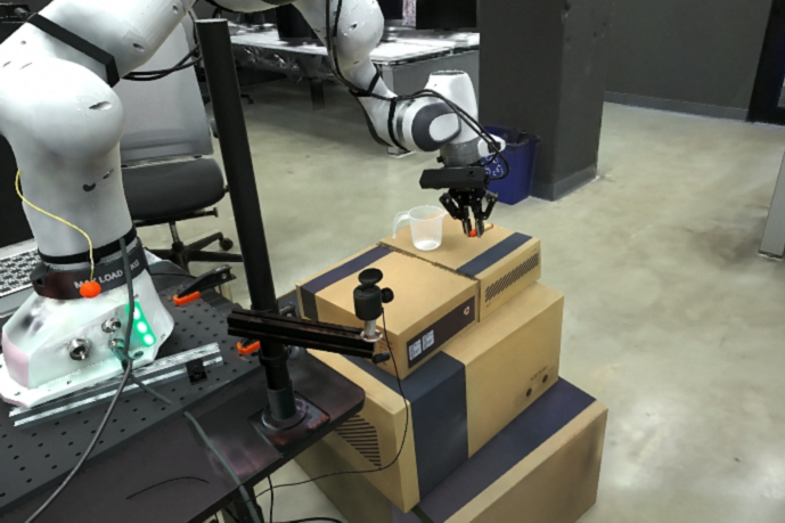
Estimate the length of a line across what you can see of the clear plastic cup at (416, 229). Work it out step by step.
True size ≈ 10.0 cm
Opposite edges: (413, 245), (423, 206)
Size in the image = √((423 - 413)² + (245 - 206)²) = 40 px
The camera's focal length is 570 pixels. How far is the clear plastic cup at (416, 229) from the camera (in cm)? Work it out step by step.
Distance from the camera = focal length · true size / size in the image = 570 · 10.0 / 40 = 142.5 cm
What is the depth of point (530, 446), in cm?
129.3
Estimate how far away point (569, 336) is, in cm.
223.0
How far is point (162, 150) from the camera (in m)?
2.563
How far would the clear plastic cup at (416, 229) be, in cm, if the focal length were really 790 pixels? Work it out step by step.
Distance from the camera = focal length · true size / size in the image = 790 · 10.0 / 40 = 197.5 cm
